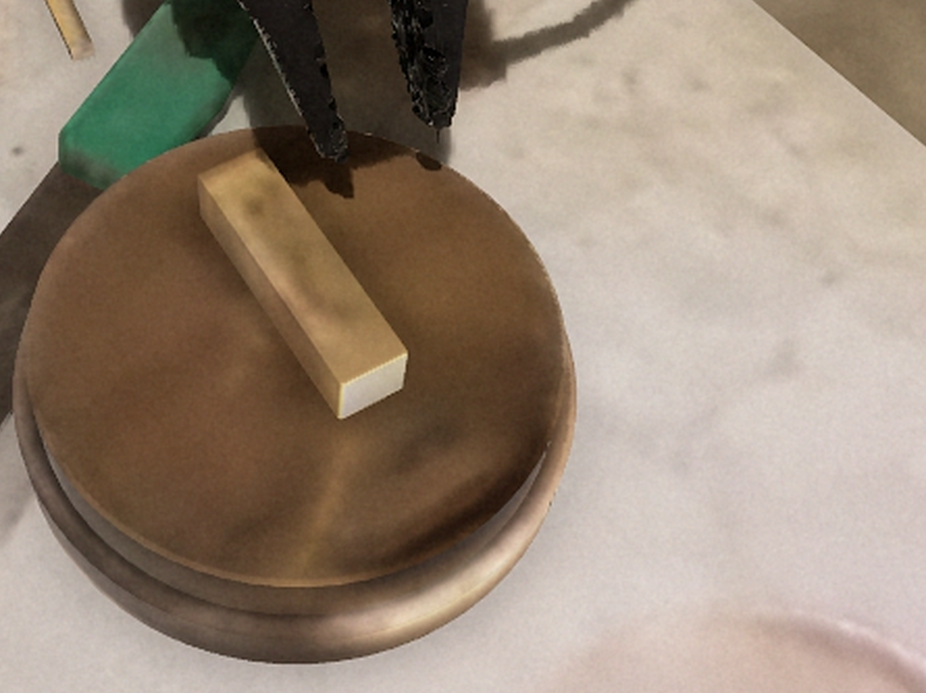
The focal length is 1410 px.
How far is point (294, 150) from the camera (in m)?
0.30
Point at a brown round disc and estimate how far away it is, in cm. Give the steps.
Location: (354, 346)
Edges: (13, 394), (575, 394)
Apparent span = 575 − 13 = 562 px
Physical span ≈ 10.9 cm
Distance = focal length × physical span ÷ apparent span = 1410 × 10.9 ÷ 562 = 27.3 cm
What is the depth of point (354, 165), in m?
0.30
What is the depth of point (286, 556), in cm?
25.8
